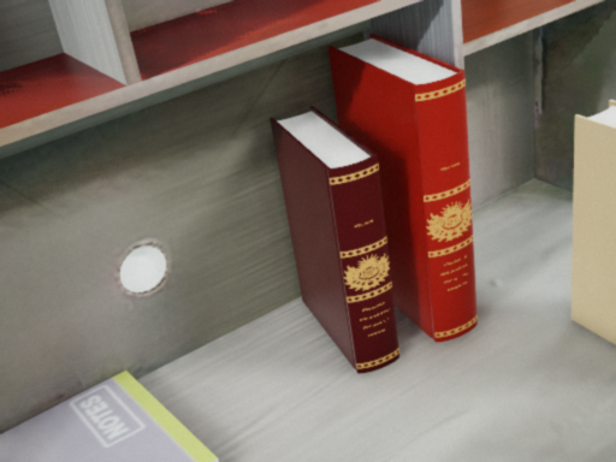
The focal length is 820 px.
At what distance from the camera does the dark maroon book located at 318,185 appear in inches?

29.1

How far does the point at 371,220 lie from the point of view of this shot in inches?

28.8

How far from the camera would you say the point at 413,264 is in inches?

32.3

Less than 10 inches from the camera: is that where the point at 344,173 is? (Y/N)

N

If you stretched a string from the dark maroon book located at 318,185 straight to the point at 344,173, how long would it be in inches?

1.8

how far between the point at 113,431 and the point at 371,220
Use inches.

12.1

Report the point-to-point distance between the point at 413,264 and the point at 280,131. Use inches.

7.3

Say how far the point at 347,326 is from the point at 603,311. Use inches.

9.7

